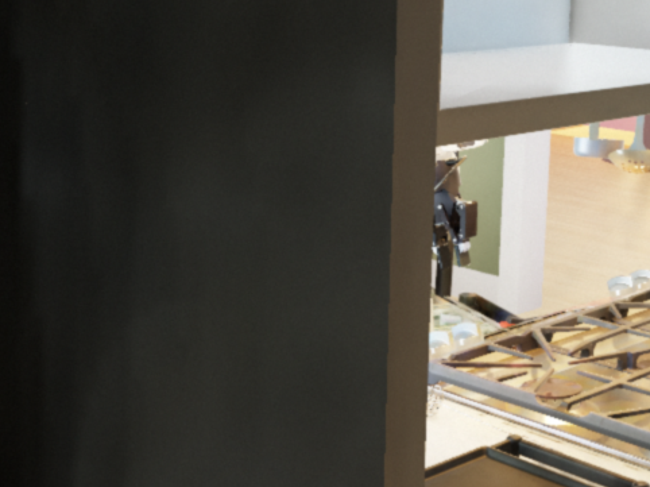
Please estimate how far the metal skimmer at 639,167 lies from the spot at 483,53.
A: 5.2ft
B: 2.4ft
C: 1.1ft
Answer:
C
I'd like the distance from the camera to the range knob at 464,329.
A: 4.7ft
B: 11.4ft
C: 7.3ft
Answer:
C
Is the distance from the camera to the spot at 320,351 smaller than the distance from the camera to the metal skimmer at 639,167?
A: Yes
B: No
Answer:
A
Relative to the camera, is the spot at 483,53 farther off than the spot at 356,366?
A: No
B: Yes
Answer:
B
